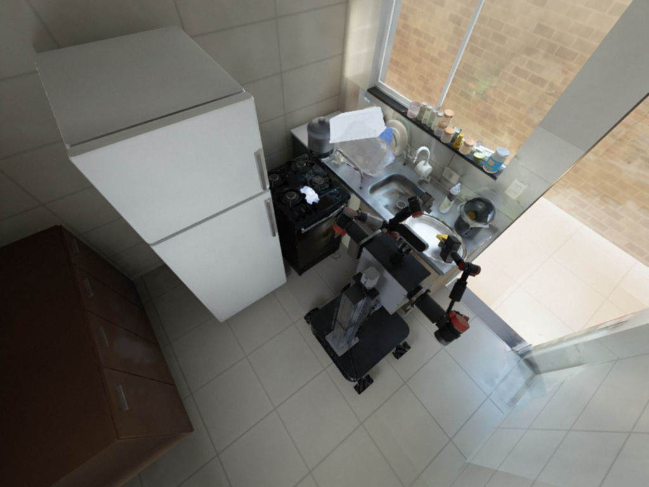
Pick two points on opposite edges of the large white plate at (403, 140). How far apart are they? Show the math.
True span ≈ 24.4 cm
Edges: (393, 119), (402, 152)
Apparent span = √((402 - 393)² + (152 - 119)²) = 34 px
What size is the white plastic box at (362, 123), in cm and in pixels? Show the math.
True span ≈ 40.1 cm
Edges: (330, 129), (384, 120)
Apparent span = √((384 - 330)² + (129 - 120)²) = 55 px
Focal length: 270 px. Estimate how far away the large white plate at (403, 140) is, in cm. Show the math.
Distance from the camera = focal length · true span / apparent span = 270 · 24.4 / 34 = 193.8 cm
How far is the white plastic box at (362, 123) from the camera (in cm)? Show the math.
Distance from the camera = focal length · true span / apparent span = 270 · 40.1 / 55 = 196.9 cm
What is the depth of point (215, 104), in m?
1.026
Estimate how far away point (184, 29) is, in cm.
148.6
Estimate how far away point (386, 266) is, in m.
1.269
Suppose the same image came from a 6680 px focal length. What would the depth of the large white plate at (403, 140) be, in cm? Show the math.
Distance from the camera = focal length · true span / apparent span = 6680 · 24.4 / 34 = 4793.9 cm
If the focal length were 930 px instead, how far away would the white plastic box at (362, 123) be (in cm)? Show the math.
Distance from the camera = focal length · true span / apparent span = 930 · 40.1 / 55 = 678.1 cm
